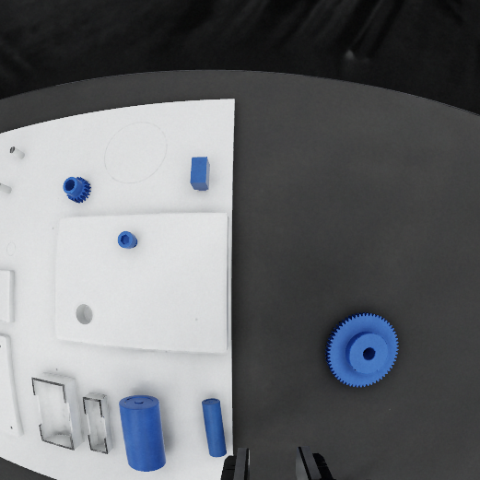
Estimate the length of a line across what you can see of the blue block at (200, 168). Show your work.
Actual size: about 2.7 cm
Endpoints: (199, 190), (201, 156)
Size in pixels = sqrt((201 - 199)^2 + (190 - 156)^2) = 34 px
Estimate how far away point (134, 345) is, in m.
0.218
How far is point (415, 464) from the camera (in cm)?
22.2
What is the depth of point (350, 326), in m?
0.230
